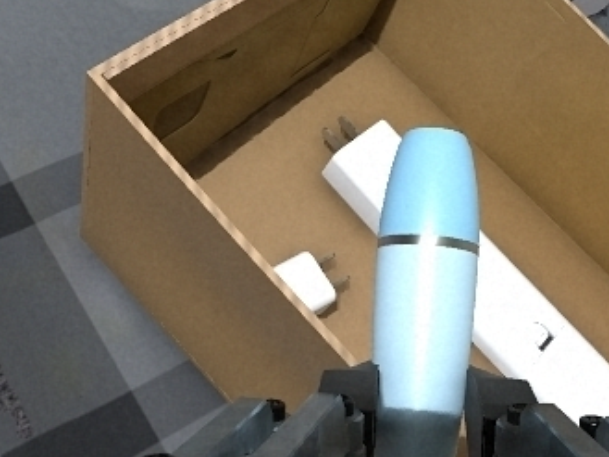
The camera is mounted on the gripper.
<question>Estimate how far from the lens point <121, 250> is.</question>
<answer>37.3 centimeters</answer>
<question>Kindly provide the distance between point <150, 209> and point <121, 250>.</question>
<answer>5.2 centimeters</answer>
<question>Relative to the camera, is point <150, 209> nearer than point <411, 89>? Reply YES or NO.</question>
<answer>YES</answer>
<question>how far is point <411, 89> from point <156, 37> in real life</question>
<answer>21.7 centimeters</answer>
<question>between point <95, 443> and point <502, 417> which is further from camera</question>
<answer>point <95, 443></answer>
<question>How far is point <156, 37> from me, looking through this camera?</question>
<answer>30.5 centimeters</answer>
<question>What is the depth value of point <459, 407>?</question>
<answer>21.2 centimeters</answer>
